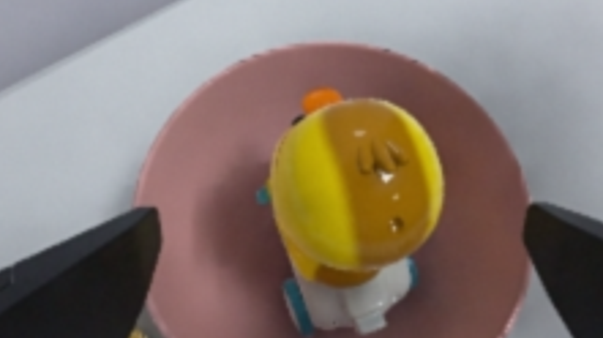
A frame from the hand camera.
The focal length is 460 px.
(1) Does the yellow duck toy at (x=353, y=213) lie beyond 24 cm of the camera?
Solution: no
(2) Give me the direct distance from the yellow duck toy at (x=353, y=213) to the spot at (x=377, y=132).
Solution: 2.2 cm
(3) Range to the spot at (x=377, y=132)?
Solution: 11.9 cm
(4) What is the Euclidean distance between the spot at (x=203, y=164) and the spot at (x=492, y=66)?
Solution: 19.1 cm
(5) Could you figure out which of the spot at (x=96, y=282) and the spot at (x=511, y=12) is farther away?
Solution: the spot at (x=511, y=12)
